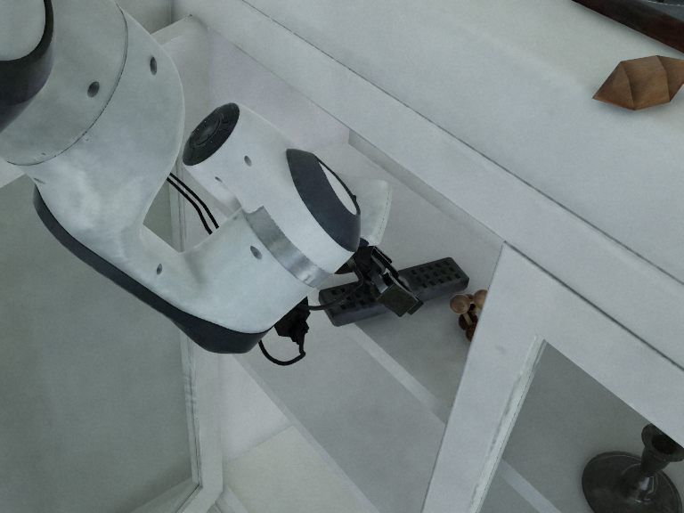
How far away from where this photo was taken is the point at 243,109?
62.6 centimetres

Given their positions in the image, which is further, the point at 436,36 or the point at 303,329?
the point at 303,329

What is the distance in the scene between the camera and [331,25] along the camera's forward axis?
2.095ft

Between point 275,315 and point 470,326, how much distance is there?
0.312 meters

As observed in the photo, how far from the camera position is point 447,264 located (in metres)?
0.929

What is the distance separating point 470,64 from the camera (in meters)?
0.531

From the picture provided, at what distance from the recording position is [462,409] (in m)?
0.690

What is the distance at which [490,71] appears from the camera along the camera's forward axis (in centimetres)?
51.9

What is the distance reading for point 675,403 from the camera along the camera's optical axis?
49.8 centimetres

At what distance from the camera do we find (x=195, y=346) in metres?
1.115

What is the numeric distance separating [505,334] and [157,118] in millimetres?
337

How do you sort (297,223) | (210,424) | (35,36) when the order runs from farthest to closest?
1. (210,424)
2. (297,223)
3. (35,36)

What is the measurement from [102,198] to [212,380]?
0.819 meters

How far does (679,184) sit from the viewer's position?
437 millimetres

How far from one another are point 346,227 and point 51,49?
0.348 m

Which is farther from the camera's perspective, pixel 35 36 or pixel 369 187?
pixel 369 187

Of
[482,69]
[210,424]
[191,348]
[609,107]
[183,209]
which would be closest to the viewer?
[609,107]

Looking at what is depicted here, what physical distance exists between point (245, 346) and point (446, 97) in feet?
0.869

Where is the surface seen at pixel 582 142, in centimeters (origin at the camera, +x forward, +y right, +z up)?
(48.0, 15.7, 7.5)

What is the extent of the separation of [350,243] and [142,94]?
0.800ft

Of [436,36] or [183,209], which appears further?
[183,209]

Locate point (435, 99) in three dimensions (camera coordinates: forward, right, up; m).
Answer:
(0.571, 0.073, 0.122)

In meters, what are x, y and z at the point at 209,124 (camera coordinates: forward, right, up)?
(0.636, -0.115, 0.115)
